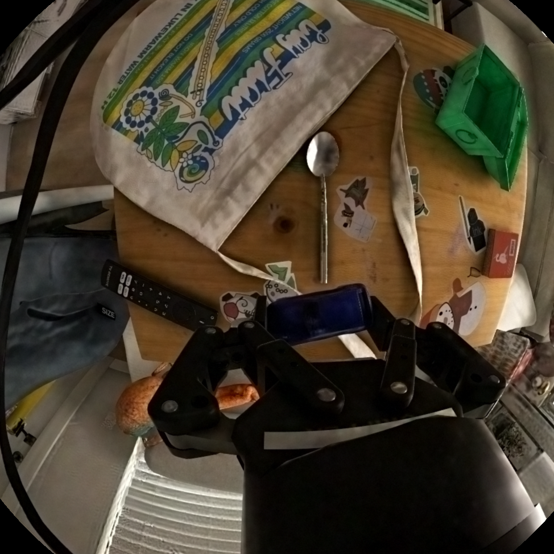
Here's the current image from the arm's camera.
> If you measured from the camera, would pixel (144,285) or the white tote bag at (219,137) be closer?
white tote bag at (219,137)
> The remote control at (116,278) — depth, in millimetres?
253
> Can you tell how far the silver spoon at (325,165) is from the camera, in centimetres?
23.5
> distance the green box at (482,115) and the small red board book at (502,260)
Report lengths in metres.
0.213
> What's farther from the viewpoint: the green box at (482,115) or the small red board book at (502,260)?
small red board book
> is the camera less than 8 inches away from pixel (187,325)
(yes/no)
no
